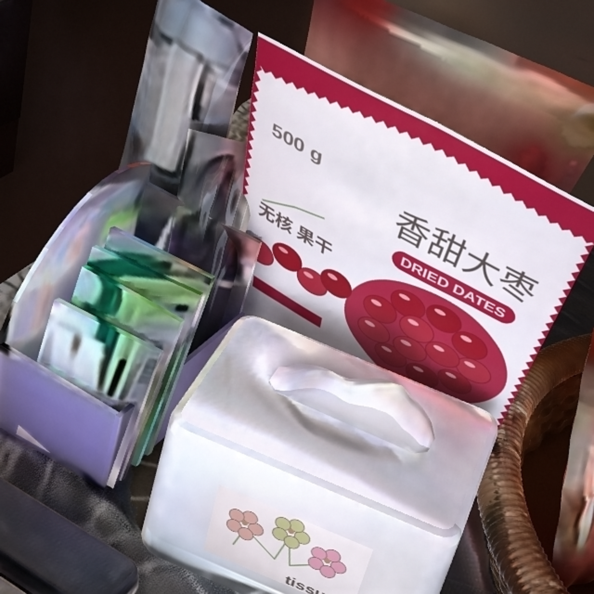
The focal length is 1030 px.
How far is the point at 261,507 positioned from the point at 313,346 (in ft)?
0.34

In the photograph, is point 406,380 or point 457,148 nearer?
point 457,148

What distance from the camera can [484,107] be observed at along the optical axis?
24.43 inches

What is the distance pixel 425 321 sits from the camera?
57.3 centimetres

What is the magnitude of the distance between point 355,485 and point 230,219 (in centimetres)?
18.9

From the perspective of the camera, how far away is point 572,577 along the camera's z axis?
0.57m

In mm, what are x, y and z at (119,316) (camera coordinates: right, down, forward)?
(-93, 10, 538)

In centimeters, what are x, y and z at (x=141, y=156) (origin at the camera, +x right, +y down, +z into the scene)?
(-9.6, -8.7, 63.8)

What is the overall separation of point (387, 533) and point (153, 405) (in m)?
0.16

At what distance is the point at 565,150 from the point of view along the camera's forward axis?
61.5 centimetres

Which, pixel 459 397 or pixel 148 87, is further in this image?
pixel 148 87

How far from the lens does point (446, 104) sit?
628 mm

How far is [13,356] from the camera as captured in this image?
54.8 cm

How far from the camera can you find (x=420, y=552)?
47.9 centimetres

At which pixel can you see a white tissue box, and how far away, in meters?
(297,418), 0.512 meters

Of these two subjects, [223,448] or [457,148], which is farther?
[457,148]

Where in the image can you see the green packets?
(113, 313)

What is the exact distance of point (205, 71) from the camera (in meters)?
0.60

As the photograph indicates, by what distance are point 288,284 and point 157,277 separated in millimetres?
96
